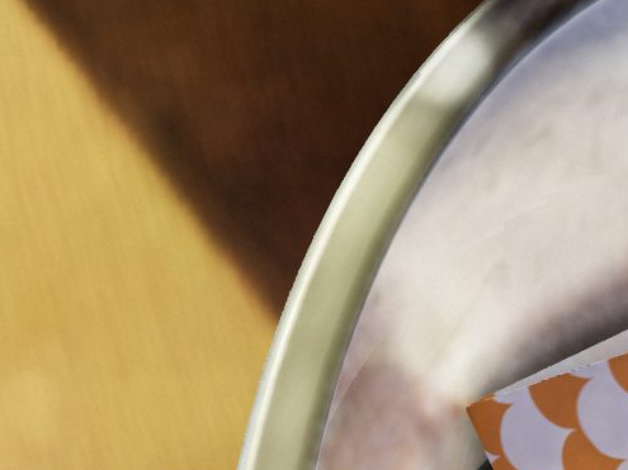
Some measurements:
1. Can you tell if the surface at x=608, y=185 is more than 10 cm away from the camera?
Yep.
